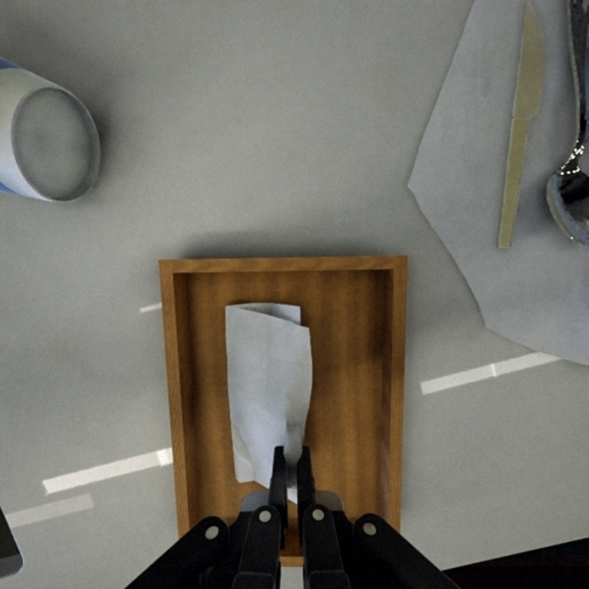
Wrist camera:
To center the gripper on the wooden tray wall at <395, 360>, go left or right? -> For the wooden tray wall at <395, 360>, it's right.
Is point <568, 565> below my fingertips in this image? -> Yes.
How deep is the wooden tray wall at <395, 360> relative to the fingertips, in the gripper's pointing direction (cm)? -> Around 1.9 centimeters forward.
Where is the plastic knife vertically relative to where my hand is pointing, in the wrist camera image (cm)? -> Just 18.9 centimeters up.
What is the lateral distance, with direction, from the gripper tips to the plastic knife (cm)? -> From here, 14.5 centimeters to the right.
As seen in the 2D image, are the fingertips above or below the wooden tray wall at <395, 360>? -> The fingertips appear below the wooden tray wall at <395, 360> in the 2D image.
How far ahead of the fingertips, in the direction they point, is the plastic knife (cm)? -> 3.8 centimeters forward.
